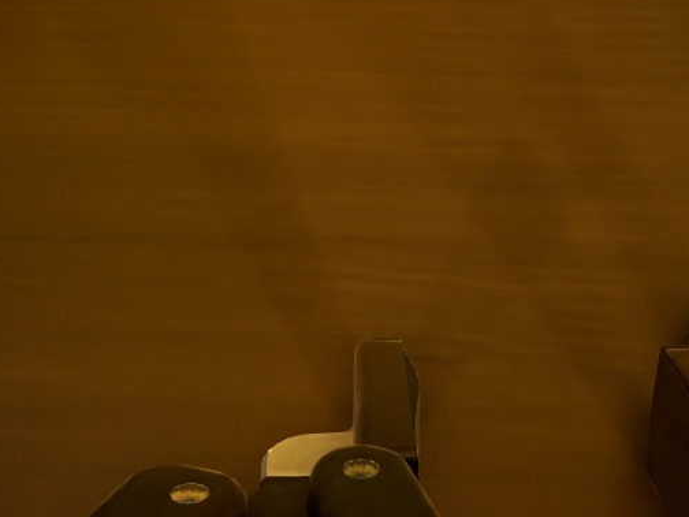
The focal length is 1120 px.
<question>So how far away from us is the surface at [264, 343] in this picture? (in centimeters) Just the number.</question>
<answer>18.6</answer>
<question>Along the viewing direction, how far away is the surface at [77, 322]? (in centimeters) Just the number.</question>
<answer>18.7</answer>
<question>Is the surface at [37, 364] further back in the scene than the surface at [308, 62]? Write 1 for yes and 0 for no.</question>
<answer>0</answer>
<question>Does the camera see the surface at [183, 21] at a greater distance than the surface at [669, 398]? Write 1 for yes and 0 for no.</question>
<answer>1</answer>
